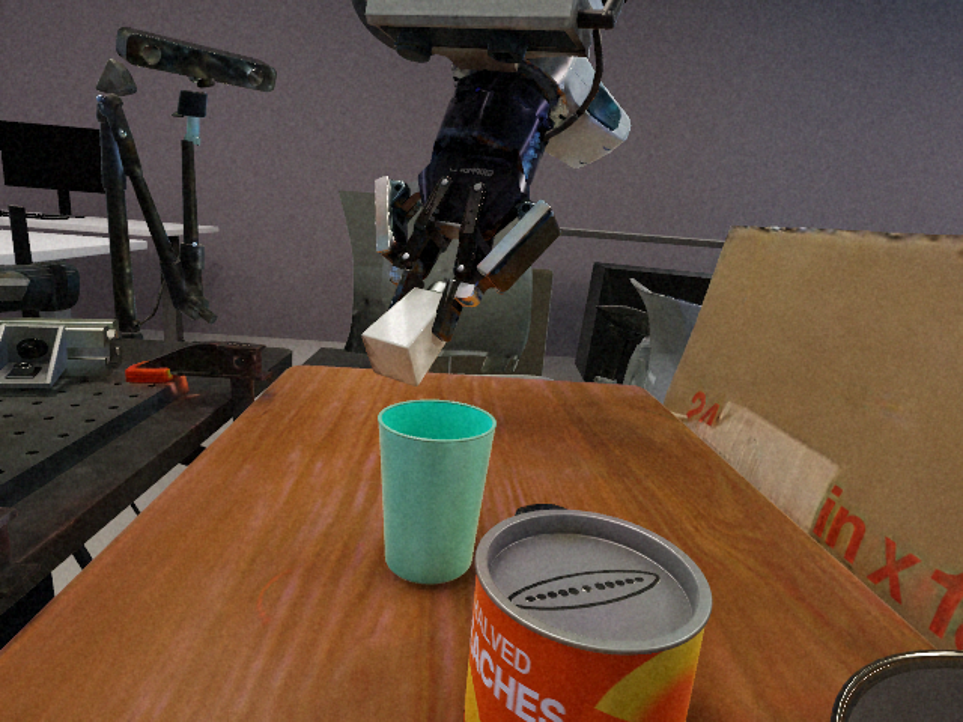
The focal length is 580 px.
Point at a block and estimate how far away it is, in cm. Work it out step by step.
Pixel: (397, 355)
Endpoints: (392, 307), (436, 356)
Size in the image = √((436 − 392)² + (356 − 307)²) = 66 px
Physical size ≈ 4.3 cm
Depth = focal length × physical size ÷ size in the image = 580 × 4.3 ÷ 66 = 37.8 cm
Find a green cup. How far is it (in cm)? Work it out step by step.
Pixel: (431, 515)
Endpoints: (437, 400), (437, 583)
Size in the image = 583 − 400 = 183 px
Physical size ≈ 7.8 cm
Depth = focal length × physical size ÷ size in the image = 580 × 7.8 ÷ 183 = 24.7 cm
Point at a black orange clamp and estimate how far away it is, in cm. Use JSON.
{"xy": [202, 354], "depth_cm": 45.1}
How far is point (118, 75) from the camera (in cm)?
57.4
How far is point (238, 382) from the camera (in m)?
0.46
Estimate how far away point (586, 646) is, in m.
0.13
